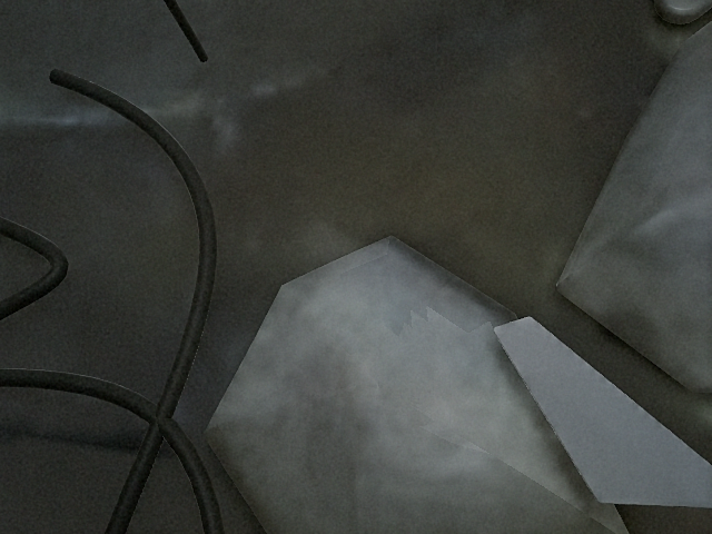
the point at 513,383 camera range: 27.4 cm
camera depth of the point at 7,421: 32.9 cm
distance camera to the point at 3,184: 37.6 cm
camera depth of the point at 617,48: 34.4 cm
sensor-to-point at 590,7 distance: 35.4 cm
